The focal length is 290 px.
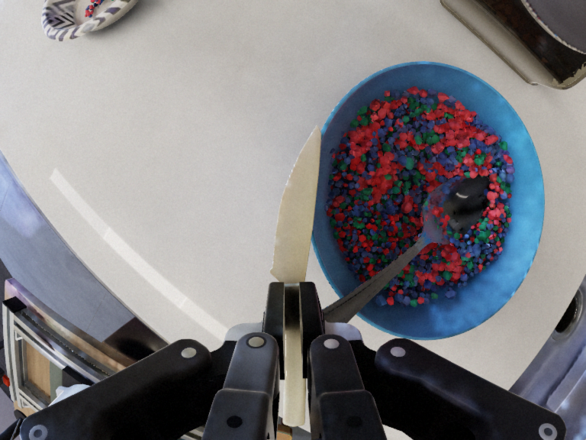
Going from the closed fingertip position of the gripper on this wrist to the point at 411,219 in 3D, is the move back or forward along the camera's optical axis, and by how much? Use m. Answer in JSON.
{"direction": "forward", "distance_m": 0.067}

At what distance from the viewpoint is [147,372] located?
0.060 metres

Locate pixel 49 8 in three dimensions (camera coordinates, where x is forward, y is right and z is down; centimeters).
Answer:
(16.9, -25.8, -22.4)

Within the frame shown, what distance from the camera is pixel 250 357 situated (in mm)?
70

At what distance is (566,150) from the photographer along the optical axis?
0.700ft

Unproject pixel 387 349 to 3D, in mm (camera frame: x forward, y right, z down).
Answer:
(72, 26, 36)

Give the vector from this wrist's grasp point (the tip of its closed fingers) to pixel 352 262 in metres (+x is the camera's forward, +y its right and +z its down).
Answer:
(0.067, 0.039, -0.007)

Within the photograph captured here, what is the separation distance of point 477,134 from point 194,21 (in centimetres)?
25.1

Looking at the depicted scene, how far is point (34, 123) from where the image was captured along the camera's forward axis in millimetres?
211

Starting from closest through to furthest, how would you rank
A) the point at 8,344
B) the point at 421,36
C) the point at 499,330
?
the point at 421,36, the point at 499,330, the point at 8,344

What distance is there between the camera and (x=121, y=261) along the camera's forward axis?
0.222 metres

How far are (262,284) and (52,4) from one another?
14.53 inches

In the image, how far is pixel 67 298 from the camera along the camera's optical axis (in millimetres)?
1116

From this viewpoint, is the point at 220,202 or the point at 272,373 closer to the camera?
the point at 272,373

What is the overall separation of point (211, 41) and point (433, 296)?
0.269 m

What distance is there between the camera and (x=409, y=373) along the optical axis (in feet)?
0.205

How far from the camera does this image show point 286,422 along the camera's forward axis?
12.6 cm

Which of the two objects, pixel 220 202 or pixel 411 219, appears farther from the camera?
pixel 220 202

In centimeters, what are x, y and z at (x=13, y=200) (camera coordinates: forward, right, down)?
(107.8, -155.8, -10.8)

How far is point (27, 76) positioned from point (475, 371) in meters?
0.597

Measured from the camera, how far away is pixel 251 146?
0.215 metres

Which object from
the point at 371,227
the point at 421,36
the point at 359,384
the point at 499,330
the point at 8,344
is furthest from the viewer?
the point at 8,344

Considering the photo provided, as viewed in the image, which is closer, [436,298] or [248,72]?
[436,298]

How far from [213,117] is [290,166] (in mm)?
73

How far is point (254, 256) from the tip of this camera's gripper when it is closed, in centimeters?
10.4

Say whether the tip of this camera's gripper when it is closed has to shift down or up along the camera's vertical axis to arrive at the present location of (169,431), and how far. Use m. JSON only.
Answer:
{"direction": "down", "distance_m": 0.027}

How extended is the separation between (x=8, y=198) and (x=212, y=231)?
1775mm
